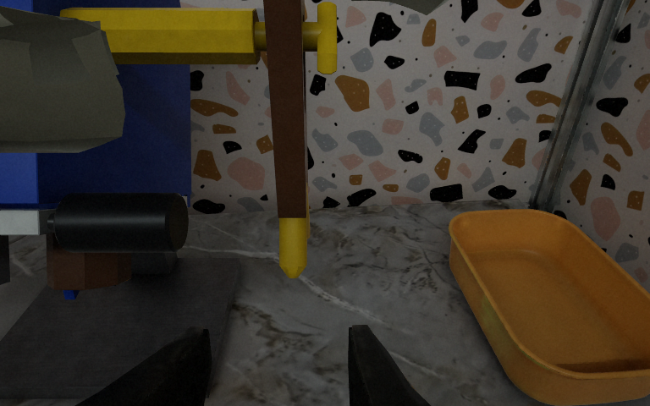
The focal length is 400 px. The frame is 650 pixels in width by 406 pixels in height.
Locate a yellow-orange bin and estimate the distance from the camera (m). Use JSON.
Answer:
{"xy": [560, 307], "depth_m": 0.469}

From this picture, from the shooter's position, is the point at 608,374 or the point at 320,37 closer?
the point at 320,37

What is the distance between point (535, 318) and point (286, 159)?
0.419m

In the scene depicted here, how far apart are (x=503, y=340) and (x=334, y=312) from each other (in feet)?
0.586

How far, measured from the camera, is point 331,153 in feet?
2.066

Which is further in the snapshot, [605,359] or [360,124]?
[360,124]

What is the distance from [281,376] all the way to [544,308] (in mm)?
312

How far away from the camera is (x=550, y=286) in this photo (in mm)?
498

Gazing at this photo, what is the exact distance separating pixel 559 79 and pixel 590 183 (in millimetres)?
164

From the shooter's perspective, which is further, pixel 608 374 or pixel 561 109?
pixel 561 109

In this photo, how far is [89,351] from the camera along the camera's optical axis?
395 millimetres

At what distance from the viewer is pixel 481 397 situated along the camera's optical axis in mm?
377

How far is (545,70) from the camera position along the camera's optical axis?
0.592 m

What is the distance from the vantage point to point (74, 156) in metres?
0.145

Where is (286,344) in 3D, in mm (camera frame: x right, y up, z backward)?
(-41, -151, -426)

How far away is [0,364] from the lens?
1.252 feet

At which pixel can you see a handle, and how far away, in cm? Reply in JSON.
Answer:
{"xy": [294, 211], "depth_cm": 16.8}

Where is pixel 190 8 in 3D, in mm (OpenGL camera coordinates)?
(-47, 69, -142)

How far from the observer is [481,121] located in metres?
0.625
